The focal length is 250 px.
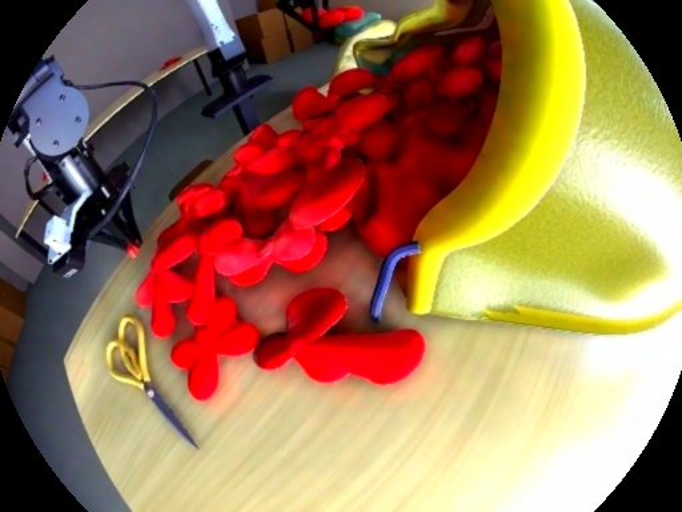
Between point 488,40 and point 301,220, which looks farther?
point 488,40

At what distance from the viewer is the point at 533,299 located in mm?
196

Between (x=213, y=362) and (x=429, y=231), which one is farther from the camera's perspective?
(x=213, y=362)

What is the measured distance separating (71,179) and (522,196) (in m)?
0.368

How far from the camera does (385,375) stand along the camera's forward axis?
18.0 cm

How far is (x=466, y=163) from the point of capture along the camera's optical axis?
0.198 meters

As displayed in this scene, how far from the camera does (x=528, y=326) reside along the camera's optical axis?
194 millimetres

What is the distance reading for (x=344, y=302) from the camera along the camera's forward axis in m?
0.204

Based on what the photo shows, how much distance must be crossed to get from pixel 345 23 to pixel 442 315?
1692 mm

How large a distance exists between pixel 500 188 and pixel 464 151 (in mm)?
137

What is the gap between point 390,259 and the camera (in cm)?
18.5

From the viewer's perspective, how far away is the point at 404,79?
0.722 feet

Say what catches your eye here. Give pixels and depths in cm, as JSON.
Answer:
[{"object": "red lobed decoration", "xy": [468, 83], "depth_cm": 17.6}]

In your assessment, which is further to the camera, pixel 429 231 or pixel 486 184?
pixel 429 231

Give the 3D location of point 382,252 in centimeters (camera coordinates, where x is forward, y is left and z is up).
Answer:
(23.9, -4.1, 0.3)

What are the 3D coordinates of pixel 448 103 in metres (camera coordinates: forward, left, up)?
(0.198, -0.106, 0.151)

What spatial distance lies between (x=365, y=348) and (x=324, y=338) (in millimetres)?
34

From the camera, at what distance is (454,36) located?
26.2cm
